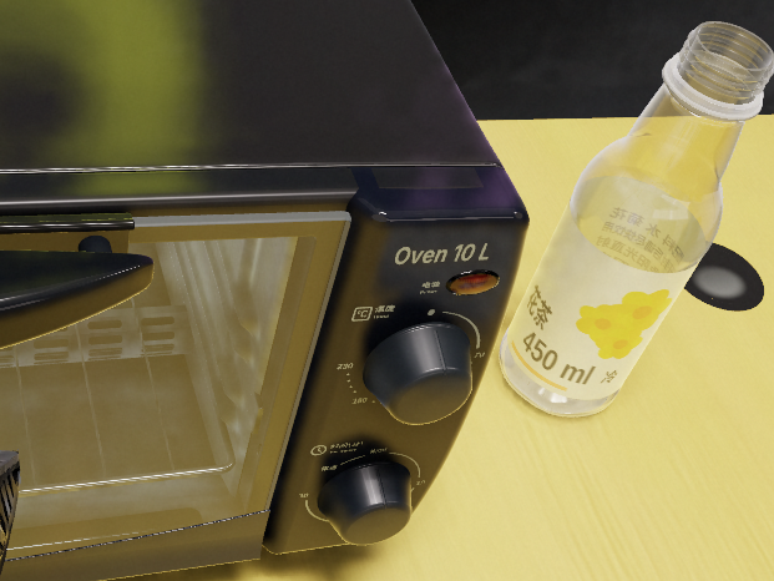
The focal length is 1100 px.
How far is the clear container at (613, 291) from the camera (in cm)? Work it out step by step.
True size ≈ 19.2 cm
Opposite edges: (545, 411), (737, 26)
Size in pixels = sqrt((737 - 545)^2 + (411 - 26)^2) = 430 px
Depth = focal length * true size / size in pixels = 1100 * 19.2 / 430 = 49.1 cm
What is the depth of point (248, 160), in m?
0.30
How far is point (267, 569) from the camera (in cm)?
46.1
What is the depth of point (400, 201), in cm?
30.8
